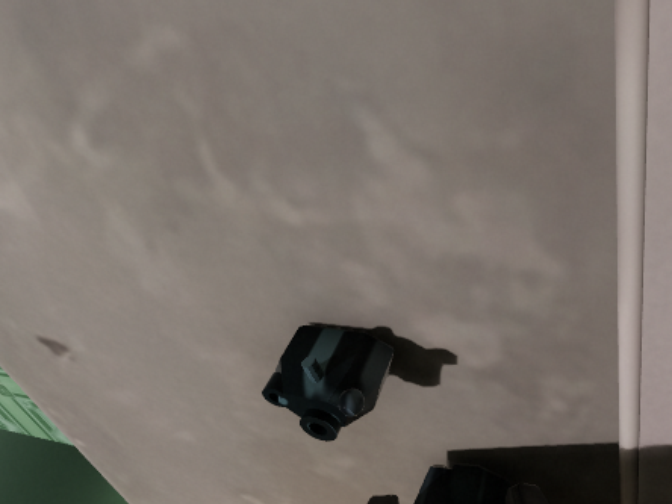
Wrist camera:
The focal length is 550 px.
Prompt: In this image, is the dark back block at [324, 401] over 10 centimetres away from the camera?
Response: No

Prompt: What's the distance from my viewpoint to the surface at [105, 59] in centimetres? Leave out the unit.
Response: 7.2

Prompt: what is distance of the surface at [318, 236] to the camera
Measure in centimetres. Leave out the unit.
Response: 7.7

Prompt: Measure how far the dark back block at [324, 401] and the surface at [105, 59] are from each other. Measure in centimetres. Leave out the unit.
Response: 5.3

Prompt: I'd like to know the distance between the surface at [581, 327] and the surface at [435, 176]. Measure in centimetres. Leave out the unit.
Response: 2.9

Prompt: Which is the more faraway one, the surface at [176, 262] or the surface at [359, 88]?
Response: surface at [176, 262]

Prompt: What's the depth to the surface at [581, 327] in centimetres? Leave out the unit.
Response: 6.9

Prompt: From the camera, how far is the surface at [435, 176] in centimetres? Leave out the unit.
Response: 6.3

